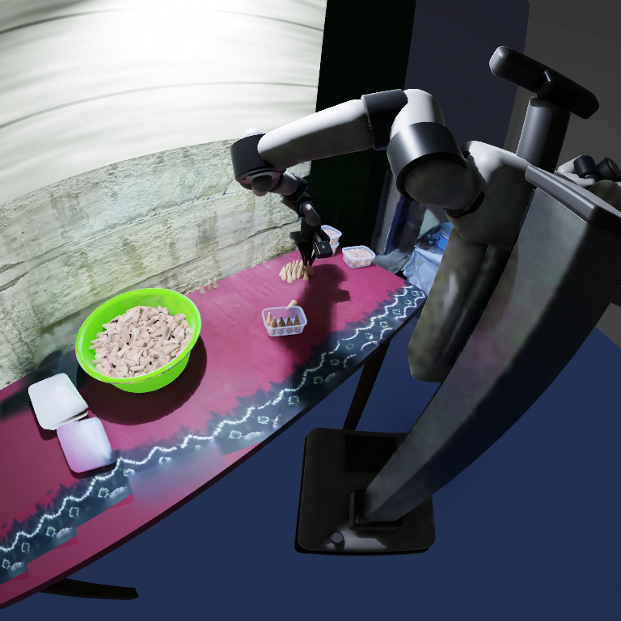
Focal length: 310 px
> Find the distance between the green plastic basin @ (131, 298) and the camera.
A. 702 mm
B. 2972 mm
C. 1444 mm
A
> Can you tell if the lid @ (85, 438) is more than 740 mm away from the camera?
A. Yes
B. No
B
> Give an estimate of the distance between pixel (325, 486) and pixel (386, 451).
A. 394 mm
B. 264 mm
B
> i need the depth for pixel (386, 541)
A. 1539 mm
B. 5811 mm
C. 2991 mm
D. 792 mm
D
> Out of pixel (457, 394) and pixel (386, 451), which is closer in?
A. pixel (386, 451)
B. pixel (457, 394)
B
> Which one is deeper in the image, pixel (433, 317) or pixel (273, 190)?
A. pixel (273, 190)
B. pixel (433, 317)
A
